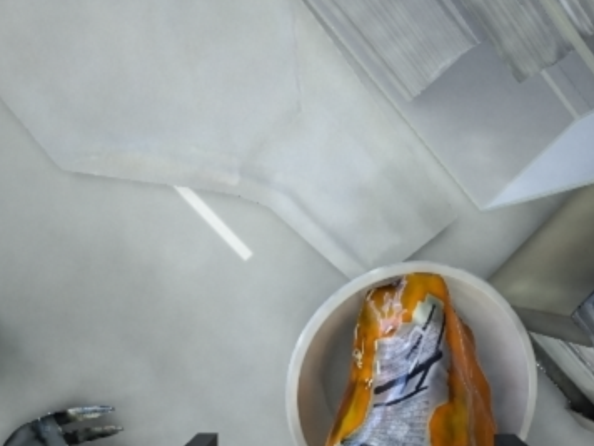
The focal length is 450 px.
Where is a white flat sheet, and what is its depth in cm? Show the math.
Location: (219, 89)
Edges: (100, 175), (301, 0)
Span in pixels = √((301 − 100)² + (175 − 0)²) = 267 px
True span ≈ 17.2 cm
Distance = focal length × true span / span in pixels = 450 × 17.2 / 267 = 29.0 cm
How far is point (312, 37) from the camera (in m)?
0.294
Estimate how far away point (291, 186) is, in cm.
29.7
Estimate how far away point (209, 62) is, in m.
0.285
